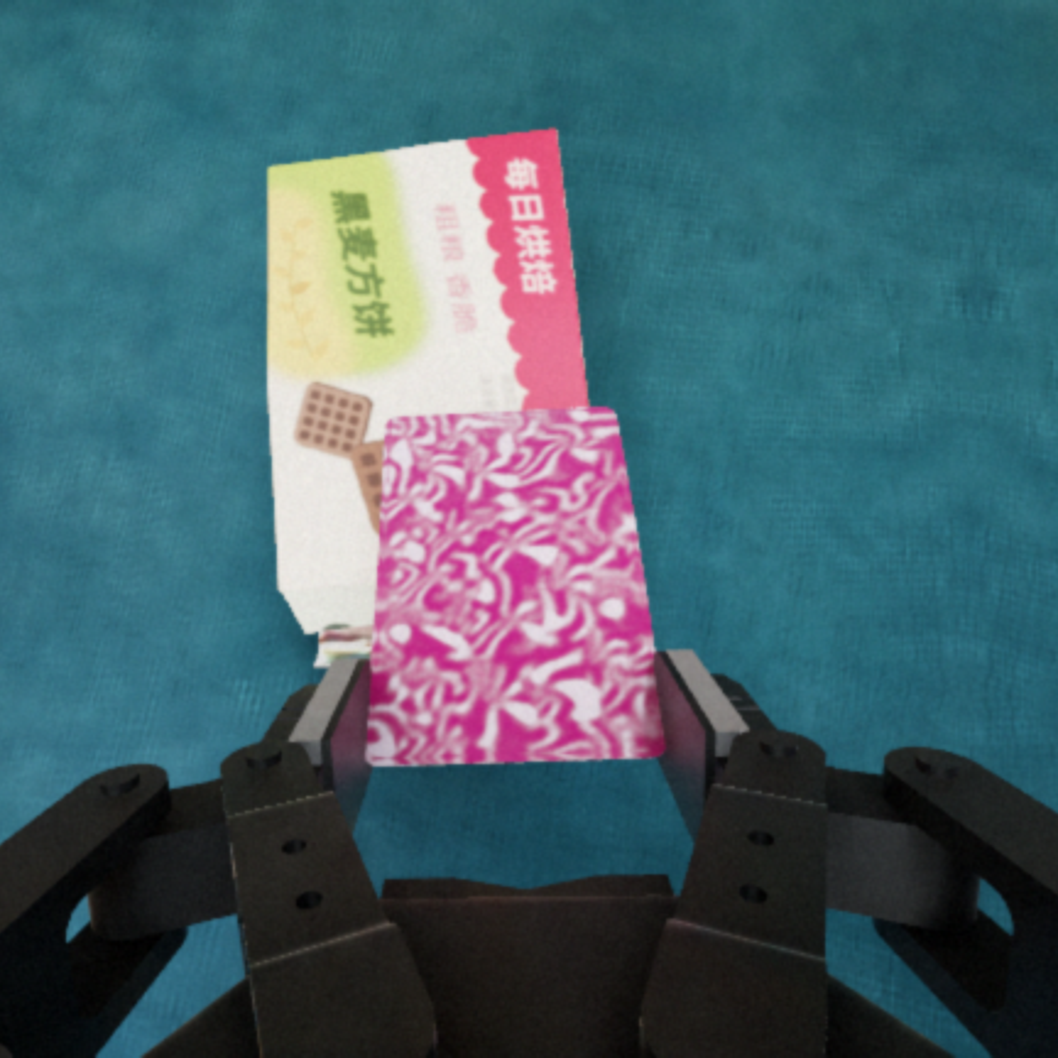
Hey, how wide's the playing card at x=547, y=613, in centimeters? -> 5.7 centimeters
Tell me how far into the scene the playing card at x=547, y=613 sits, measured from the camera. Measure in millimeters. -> Roughly 157 millimeters from the viewpoint.
